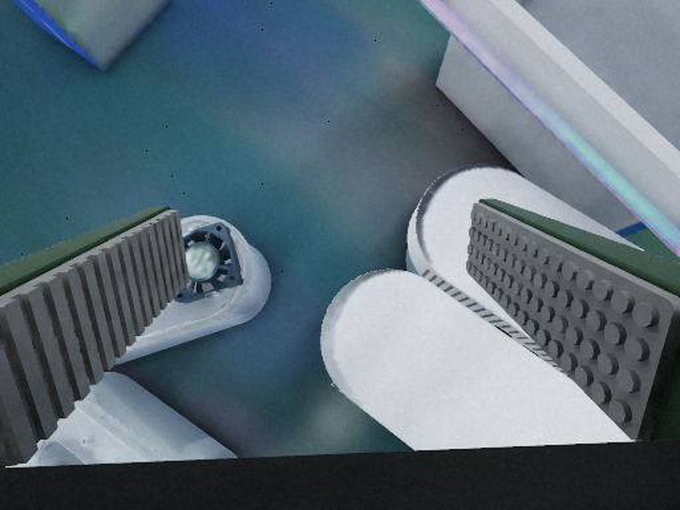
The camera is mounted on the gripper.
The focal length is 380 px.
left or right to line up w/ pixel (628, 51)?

Right

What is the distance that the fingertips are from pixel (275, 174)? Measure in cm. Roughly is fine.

19 cm

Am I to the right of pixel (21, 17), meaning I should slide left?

Yes

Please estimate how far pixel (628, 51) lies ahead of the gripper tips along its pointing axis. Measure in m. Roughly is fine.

0.15 m

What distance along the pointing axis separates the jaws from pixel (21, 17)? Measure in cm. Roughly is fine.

29 cm

